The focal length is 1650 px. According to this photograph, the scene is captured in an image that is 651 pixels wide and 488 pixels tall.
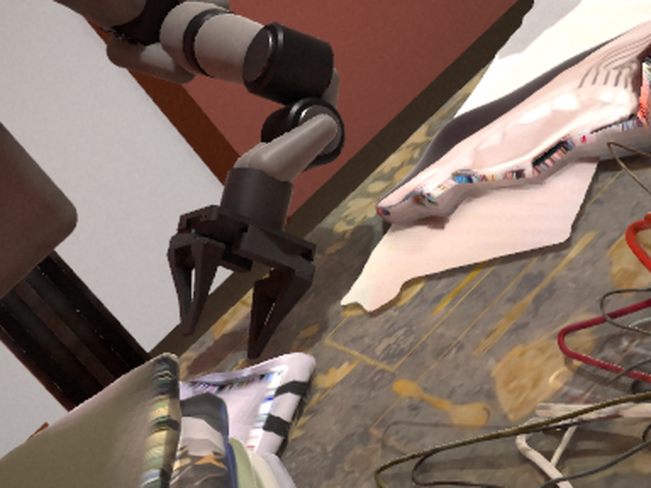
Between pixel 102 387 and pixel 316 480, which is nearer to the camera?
pixel 316 480

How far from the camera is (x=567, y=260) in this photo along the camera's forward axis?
1213 mm

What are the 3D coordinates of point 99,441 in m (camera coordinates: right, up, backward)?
(-0.129, -0.113, -0.939)

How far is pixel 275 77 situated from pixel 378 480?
1.294 ft

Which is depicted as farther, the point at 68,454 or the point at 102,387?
the point at 102,387

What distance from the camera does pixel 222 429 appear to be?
94.7 cm

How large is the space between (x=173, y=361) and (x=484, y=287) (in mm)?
345

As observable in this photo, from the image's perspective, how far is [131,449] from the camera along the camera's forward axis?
90.8 cm

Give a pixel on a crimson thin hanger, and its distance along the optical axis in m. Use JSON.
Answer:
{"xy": [561, 346], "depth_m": 1.105}

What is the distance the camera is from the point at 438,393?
1.181m

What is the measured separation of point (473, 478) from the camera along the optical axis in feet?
3.522

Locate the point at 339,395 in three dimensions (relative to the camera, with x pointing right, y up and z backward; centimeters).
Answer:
(1.1, -11.7, -126.8)

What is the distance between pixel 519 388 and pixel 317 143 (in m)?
0.336

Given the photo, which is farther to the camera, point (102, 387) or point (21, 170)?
point (102, 387)

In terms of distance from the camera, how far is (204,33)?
1508mm

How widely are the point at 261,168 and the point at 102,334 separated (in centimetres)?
41.7

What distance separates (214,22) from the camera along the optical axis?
4.938 feet

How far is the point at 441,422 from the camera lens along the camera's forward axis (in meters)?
1.149
